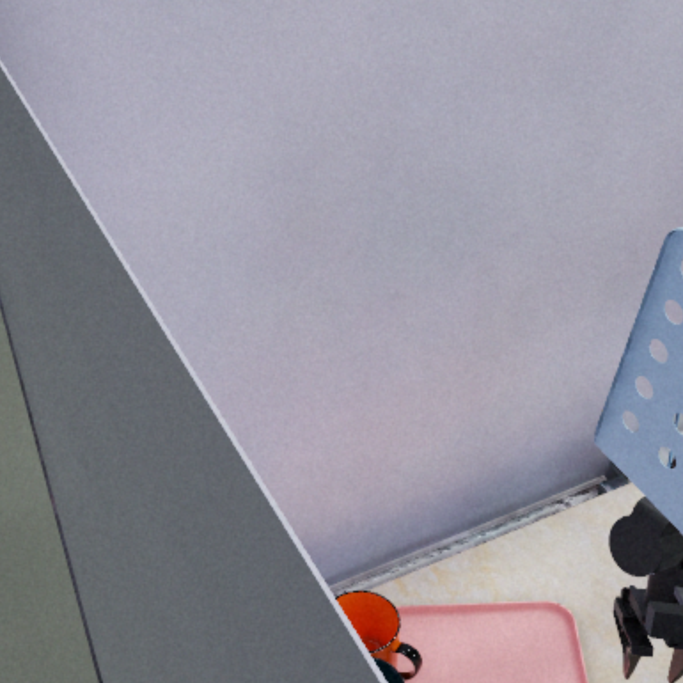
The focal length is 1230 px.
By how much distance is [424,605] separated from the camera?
4.929ft

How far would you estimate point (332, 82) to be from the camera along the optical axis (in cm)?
116.1

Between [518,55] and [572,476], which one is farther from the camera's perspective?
[572,476]

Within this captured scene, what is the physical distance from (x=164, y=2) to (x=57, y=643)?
169.2 cm

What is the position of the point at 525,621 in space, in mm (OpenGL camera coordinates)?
(226, -343, -1495)

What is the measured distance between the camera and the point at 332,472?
4.880 ft

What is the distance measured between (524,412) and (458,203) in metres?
0.375

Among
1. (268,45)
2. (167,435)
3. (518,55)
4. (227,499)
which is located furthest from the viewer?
(518,55)

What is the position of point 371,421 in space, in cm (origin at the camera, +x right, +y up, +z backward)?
(3.6, -9.5, -146.4)

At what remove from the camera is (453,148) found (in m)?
1.272

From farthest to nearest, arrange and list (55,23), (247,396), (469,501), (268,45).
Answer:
(469,501)
(247,396)
(268,45)
(55,23)

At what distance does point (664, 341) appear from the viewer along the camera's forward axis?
36.33 inches

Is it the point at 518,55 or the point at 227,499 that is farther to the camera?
the point at 518,55

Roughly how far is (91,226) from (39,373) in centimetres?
47.2

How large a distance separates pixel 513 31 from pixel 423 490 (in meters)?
0.623

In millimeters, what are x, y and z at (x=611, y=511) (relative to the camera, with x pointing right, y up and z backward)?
(361, -228, -1635)

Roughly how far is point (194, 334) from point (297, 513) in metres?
0.337

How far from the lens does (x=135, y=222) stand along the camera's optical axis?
3.786 ft

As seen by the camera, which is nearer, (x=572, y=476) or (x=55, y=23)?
(x=55, y=23)

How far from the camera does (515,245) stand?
139.7 centimetres

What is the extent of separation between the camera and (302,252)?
126.5cm

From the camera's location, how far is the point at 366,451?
1.492 m

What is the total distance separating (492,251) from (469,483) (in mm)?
375
